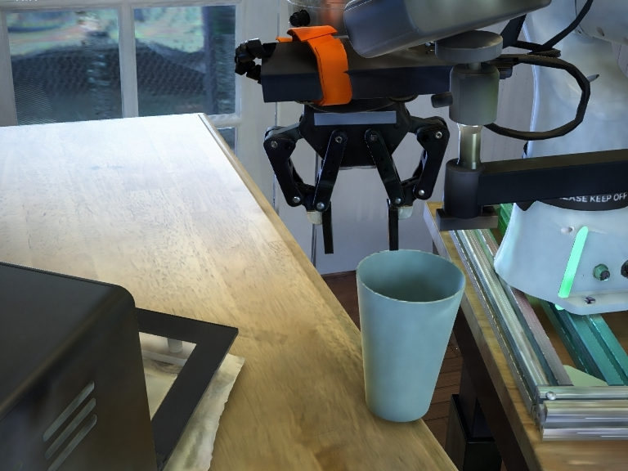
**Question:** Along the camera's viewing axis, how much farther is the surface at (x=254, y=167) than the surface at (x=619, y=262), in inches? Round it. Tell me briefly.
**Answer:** Close to 64 inches.

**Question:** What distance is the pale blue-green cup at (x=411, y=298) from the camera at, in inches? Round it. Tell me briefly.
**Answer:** Roughly 31 inches from the viewpoint.

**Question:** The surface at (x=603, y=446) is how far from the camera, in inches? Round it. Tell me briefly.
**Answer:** It's 34 inches away.

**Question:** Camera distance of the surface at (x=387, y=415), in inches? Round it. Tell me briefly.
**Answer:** Maybe 30 inches.

